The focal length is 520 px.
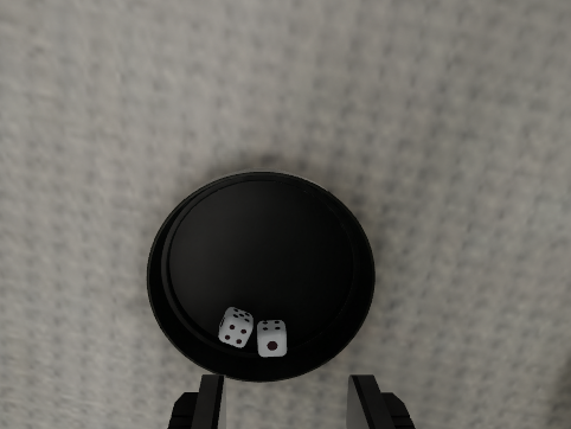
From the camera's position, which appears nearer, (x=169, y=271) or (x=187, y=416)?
(x=187, y=416)

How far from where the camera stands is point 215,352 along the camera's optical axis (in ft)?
0.67

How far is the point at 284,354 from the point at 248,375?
0.058ft

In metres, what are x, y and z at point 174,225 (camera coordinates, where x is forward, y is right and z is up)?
(0.190, -0.041, -0.004)

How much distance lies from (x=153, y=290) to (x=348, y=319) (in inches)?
2.95

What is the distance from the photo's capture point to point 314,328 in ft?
0.69

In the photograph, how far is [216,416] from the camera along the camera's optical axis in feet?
0.44

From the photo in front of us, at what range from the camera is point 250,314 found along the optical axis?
0.671ft

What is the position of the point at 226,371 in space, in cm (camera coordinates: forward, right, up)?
(19.8, -2.3, -6.0)

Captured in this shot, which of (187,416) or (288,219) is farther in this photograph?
(288,219)

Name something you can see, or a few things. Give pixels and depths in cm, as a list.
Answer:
- black dice container (329, 275): 20.4 cm

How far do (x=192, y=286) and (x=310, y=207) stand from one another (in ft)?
0.18

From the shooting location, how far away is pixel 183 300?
20.3 cm

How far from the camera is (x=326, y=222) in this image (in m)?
0.20

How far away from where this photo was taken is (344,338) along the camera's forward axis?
0.20m

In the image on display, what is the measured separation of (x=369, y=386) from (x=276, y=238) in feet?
0.23

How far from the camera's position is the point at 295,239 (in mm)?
199

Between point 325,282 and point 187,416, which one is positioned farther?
point 325,282
